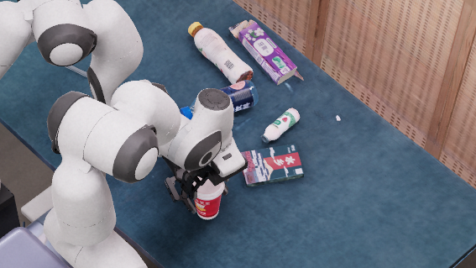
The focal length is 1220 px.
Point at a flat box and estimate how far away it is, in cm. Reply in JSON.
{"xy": [257, 170], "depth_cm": 302.8}
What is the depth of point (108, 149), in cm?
218.1
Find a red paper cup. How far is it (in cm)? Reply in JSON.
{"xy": [210, 209], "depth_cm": 291.3}
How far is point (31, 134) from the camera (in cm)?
305.4
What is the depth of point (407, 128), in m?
3.73
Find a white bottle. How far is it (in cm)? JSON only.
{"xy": [215, 54], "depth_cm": 317.2}
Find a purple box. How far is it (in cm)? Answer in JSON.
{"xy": [280, 71], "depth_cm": 318.5}
